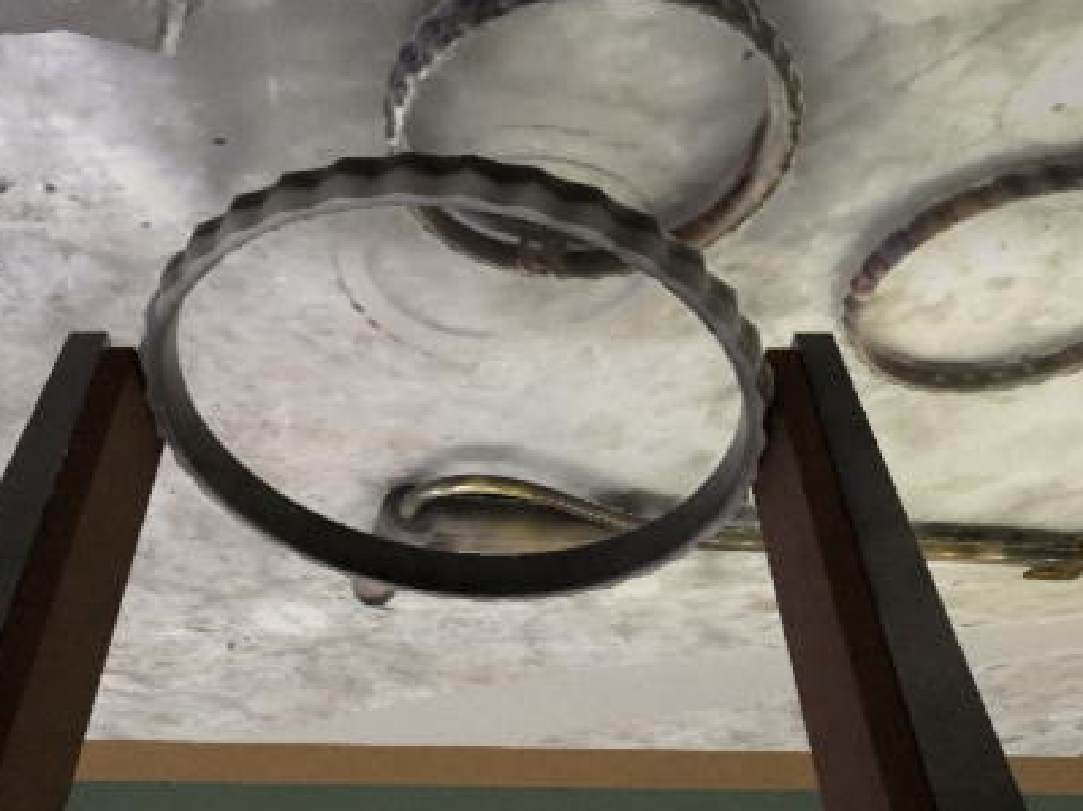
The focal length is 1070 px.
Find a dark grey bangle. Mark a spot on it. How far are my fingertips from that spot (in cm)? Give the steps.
Where the fingertips would meet: pixel (452, 393), depth ~ 11.0 cm
Dark grey bangle: pixel (321, 188), depth ~ 8.7 cm
Ahead = object depth - fingertip depth = 8.7 - 11.0 = -2.3 cm
Right of the fingertips ~ -1.0 cm
Down from the fingertips ~ -1.9 cm
Straight-line distance = sqrt(ahead**2 + right**2 + down**2) = sqrt((-2.3)**2 + (-1.0)**2 + (-1.9)**2) = 3.1 cm
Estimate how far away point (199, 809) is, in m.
0.52
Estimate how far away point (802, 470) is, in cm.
9.3
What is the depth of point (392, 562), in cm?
12.6
